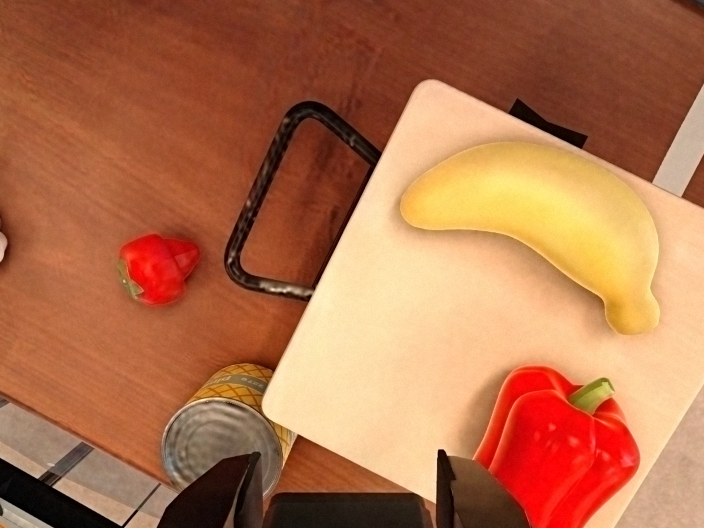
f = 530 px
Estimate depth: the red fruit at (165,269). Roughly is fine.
29 cm
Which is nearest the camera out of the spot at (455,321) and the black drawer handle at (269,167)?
The spot at (455,321)
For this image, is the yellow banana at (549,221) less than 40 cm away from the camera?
Yes
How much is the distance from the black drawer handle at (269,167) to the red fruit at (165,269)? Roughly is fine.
8 cm
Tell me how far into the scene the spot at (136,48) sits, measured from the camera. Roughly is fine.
30 cm
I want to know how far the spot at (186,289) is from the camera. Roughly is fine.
32 cm
